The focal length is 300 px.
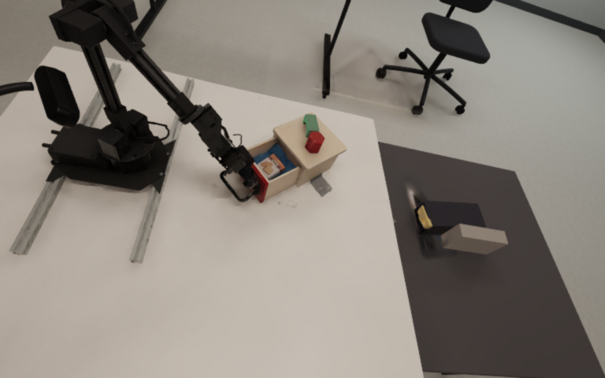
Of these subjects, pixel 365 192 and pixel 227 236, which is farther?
pixel 365 192

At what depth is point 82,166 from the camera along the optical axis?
2.244ft

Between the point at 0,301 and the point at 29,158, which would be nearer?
the point at 0,301

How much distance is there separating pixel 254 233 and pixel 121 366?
0.351 m

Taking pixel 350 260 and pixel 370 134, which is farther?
pixel 370 134

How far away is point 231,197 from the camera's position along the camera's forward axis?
0.767 meters

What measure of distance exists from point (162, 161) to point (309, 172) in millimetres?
372

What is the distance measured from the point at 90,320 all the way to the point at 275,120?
682mm

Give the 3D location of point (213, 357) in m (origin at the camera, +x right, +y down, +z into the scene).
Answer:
(-0.171, 0.323, 0.574)

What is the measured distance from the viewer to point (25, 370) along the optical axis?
49.9 centimetres

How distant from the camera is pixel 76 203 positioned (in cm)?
66.2

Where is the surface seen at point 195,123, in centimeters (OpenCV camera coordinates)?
(-18.6, -11.4, 52.2)

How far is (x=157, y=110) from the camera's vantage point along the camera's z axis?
2.804 ft

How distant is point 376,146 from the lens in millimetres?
1006

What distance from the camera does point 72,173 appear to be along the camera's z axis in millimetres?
670

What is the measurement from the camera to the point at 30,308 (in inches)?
21.41

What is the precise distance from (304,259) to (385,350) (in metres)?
0.265
